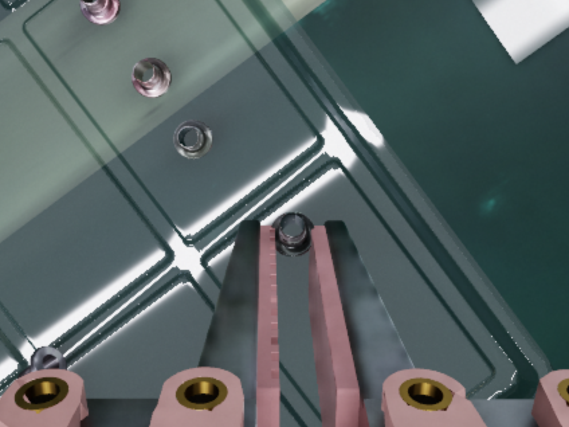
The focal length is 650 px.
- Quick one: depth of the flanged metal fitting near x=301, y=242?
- 5.2 inches.
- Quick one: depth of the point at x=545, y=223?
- 6.4 inches.
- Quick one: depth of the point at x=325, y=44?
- 6.2 inches.
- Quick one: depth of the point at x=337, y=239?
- 5.0 inches.
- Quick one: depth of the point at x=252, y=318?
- 3.9 inches.
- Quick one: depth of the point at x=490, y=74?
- 6.3 inches.
